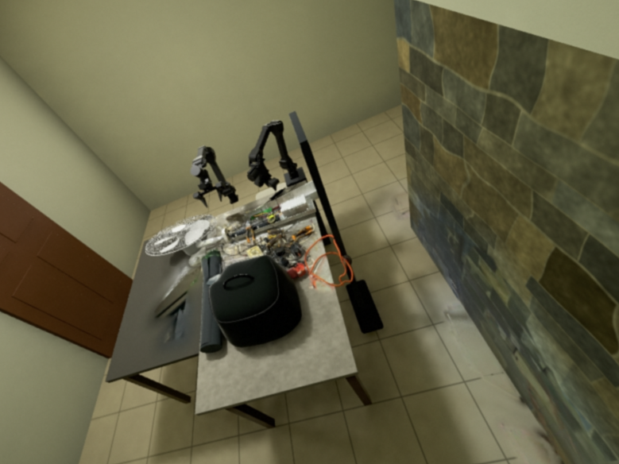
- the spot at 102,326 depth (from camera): 2.34 metres
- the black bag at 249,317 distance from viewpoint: 1.15 metres
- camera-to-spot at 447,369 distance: 1.67 metres
